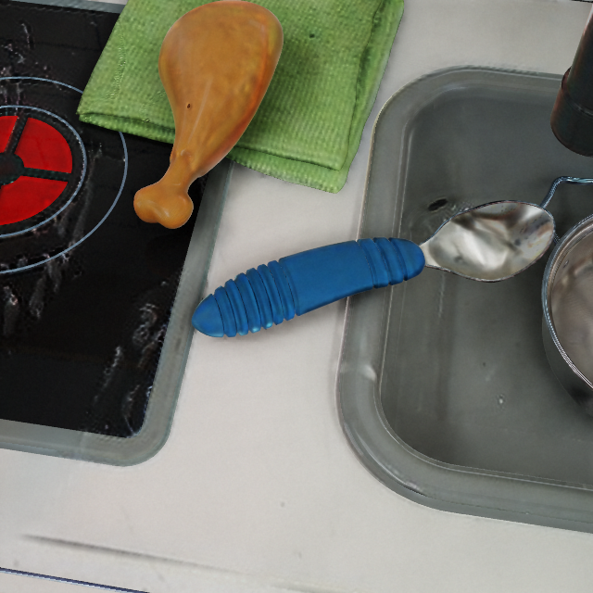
Operator: Find out if the drumstick at (213,59) is farther than 27 cm from the camera
Options: Yes | No
Robot: Yes
Operator: What's the camera's distance to point (383,512)?
Options: 31.3 cm | 19.7 cm
Robot: 31.3 cm
Operator: what's the real distance the drumstick at (213,59) to the blue handled spoon at (518,236)
Options: 12.5 cm | 51.8 cm | 25.4 cm
Robot: 12.5 cm
Operator: Can you estimate how far point (92,448) is from point (44,12)?
Options: 19.6 cm | 35.3 cm
Robot: 19.6 cm
Operator: dist point (78,564) to point (168,369)?
Options: 10.1 cm | 6.7 cm
Robot: 6.7 cm
